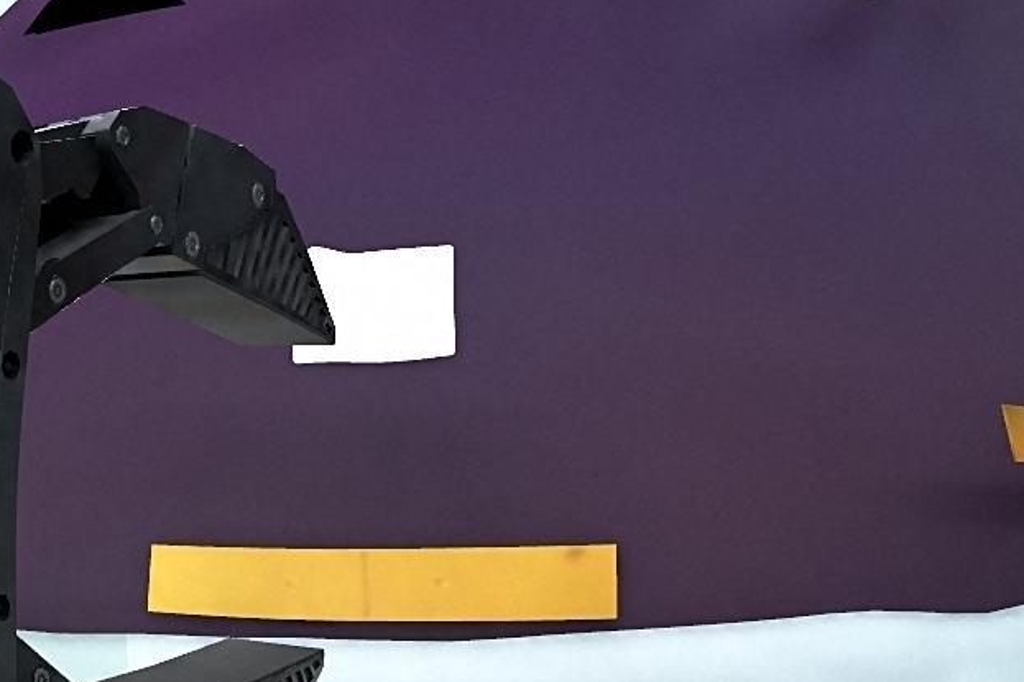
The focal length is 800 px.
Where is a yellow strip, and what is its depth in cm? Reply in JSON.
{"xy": [452, 599], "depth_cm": 26.2}
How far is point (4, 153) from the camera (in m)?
0.062
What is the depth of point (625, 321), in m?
0.277
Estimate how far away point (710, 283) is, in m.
0.280
